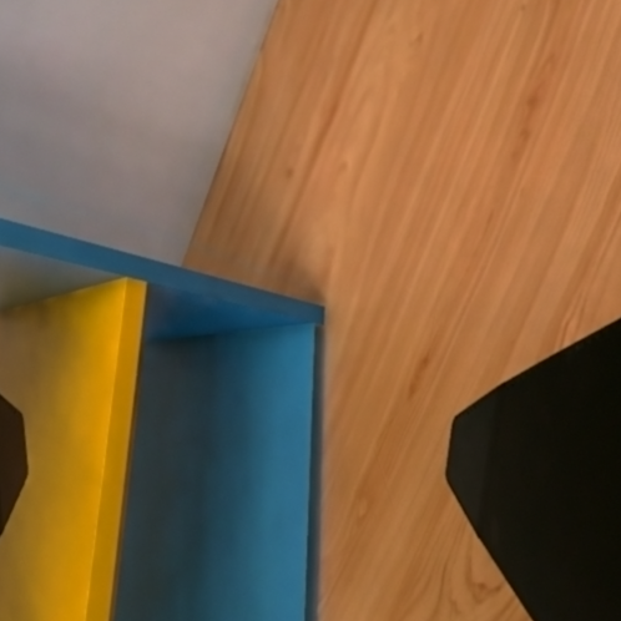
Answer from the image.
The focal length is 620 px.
Range to the spot at (559,459) (cm)? Roughly is fine.
8
So how far away from us is the spot at (442,566) in this picture (cm)? Roughly is fine.
33
what depth is the spot at (563,145) at
Answer in cm. Roughly is fine.
32
Would the spot at (276,242) be farther from the viewpoint than the spot at (574,297)? Reply YES or NO.
YES
Tell me the distance between the camera and the spot at (135,582). Answer in cm. Roughly is fine.
48
Please tell me the depth of the spot at (149,491) as seen from the camera. Answer in cm. Roughly is fine.
49
